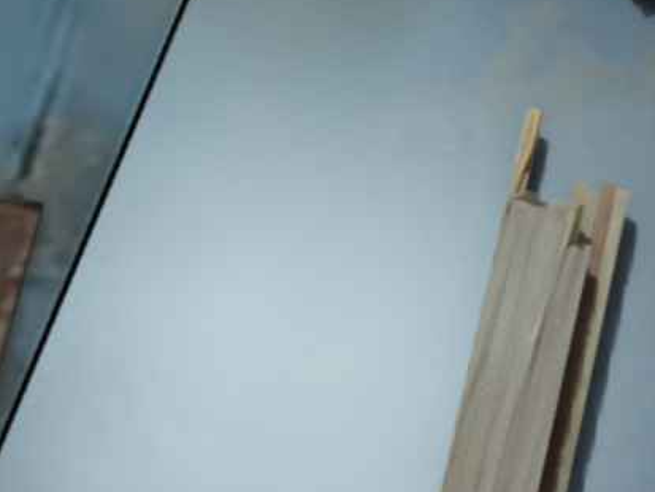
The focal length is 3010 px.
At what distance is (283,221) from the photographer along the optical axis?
285.6cm

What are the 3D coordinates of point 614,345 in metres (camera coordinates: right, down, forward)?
(0.268, 0.093, 2.812)

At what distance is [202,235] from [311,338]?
14.6 cm

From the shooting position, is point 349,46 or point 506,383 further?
point 349,46

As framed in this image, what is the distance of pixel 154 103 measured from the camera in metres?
2.897

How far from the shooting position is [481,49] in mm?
2915

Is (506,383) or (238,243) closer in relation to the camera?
(506,383)

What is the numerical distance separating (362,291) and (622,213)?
25.5 cm

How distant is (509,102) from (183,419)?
1.452 ft

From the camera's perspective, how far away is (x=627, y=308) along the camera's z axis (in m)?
2.824

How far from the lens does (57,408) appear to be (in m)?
2.794

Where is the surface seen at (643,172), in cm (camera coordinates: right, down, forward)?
(30.1, -7.0, 287.1)

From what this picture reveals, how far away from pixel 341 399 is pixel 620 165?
35.3 centimetres

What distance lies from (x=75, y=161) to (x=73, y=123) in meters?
0.039

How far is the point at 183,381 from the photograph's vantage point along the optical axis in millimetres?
2803

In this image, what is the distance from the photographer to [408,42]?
2918 millimetres

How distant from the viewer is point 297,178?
287.1 centimetres

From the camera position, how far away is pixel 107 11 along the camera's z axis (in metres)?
2.930

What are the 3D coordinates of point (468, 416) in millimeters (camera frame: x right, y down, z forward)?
(125, 151, 2660)

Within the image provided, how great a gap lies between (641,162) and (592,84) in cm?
9.2
